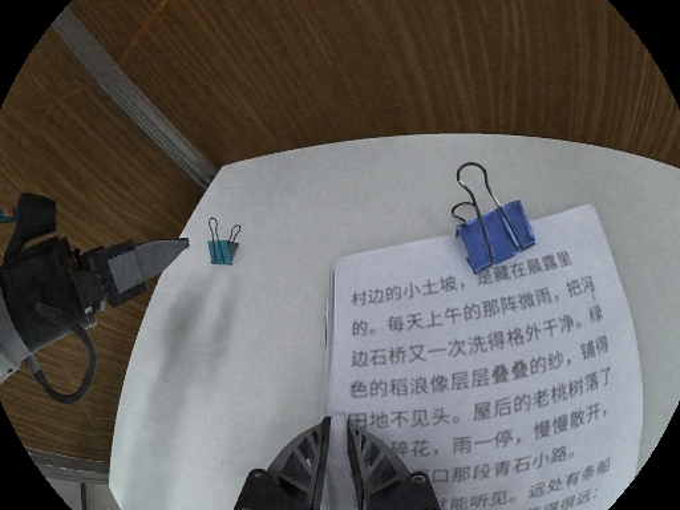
Question: How much further from the lens than the blue binder clip at (501, 231) is the teal binder clip at (223, 255)? Tell me briefly.
Answer: Something like 135 mm.

Question: Tell me the distance from the viewpoint to the spot at (488, 298). Tell me briefly.
Answer: Estimated at 137 mm.

Question: Depth of the spot at (284, 460) from the viewer? Answer in a sentence.
Answer: The camera is 82 mm from the spot at (284, 460).

Question: What distance is the spot at (144, 271) from the camera at? Answer in a sentence.
Answer: That's 144 mm.

Question: how far the teal binder clip at (223, 255) from the blue binder clip at (501, 231)
Answer in a sentence.
Answer: That's roughly 275 mm.

Question: How far is the spot at (426, 433) from the spot at (468, 438)? Tell me briefly.
Answer: About 25 mm, straight-line.

Question: At what distance from the camera does the spot at (318, 449) appear? Tell me briefly.
Answer: Somewhere near 92 mm.

Question: depth from camera for the spot at (468, 438)
Tell me briefly.
Answer: About 105 mm from the camera.

